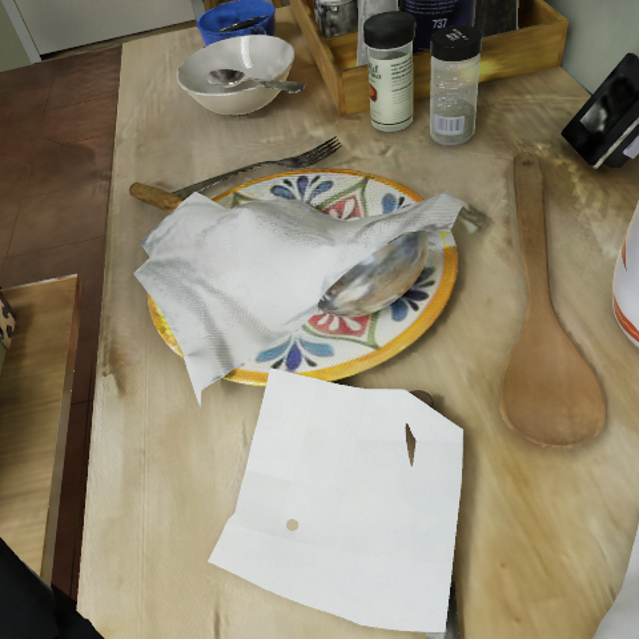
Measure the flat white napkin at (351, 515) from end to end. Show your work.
True size: about 14.7 cm
Edges: (321, 610), (393, 390)
Apparent size = sqrt((393 - 321)^2 + (610 - 390)^2) = 231 px
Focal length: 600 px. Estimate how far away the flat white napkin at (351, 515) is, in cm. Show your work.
Depth = focal length * true size / apparent size = 600 * 14.7 / 231 = 38.2 cm
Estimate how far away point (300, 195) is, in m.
0.589
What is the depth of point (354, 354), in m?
0.443
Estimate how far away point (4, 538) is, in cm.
47.1
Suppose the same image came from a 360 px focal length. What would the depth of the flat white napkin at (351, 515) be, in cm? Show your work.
Depth = focal length * true size / apparent size = 360 * 14.7 / 231 = 22.9 cm
